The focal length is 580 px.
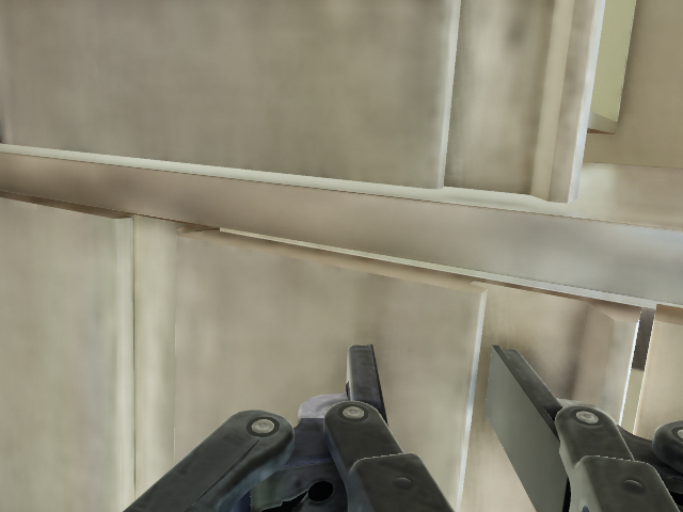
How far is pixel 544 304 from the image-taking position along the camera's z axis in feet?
0.530

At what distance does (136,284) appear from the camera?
0.839 feet

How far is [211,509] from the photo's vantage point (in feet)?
0.303

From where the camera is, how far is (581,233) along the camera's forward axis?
15.6cm

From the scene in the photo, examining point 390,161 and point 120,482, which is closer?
point 390,161

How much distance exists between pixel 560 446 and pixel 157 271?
0.182 metres

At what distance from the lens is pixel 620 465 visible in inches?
3.85

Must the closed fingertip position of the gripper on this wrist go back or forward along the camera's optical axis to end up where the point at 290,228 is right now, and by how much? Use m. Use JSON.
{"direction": "forward", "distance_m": 0.033}

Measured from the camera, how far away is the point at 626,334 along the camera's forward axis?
0.457 ft

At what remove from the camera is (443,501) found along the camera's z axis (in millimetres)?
87

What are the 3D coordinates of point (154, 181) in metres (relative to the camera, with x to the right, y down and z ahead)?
(-0.074, -0.029, 0.231)

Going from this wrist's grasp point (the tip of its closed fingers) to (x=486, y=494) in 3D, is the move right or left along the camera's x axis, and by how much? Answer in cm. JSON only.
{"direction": "right", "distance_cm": 1.9}

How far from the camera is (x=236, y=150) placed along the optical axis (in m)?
0.211

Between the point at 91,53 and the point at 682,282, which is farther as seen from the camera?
the point at 91,53

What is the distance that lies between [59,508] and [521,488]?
9.02 inches

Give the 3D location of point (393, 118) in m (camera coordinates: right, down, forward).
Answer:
(0.016, -0.042, 0.180)

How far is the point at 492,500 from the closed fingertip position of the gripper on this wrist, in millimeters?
45

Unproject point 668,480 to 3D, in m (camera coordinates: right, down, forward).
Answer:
(0.064, 0.044, 0.115)

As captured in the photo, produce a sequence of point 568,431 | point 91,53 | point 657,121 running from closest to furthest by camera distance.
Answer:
point 568,431
point 91,53
point 657,121

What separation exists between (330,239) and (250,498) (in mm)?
99

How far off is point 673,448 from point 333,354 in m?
0.096

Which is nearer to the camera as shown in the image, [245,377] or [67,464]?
[245,377]

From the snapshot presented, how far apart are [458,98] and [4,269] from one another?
0.227 m

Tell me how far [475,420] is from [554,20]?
118 mm

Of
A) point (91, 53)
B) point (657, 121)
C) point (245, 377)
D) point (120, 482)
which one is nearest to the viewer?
point (245, 377)

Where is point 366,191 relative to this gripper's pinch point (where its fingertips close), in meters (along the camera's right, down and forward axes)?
(-0.017, -0.056, 0.024)

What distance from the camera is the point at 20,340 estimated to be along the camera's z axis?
0.923ft
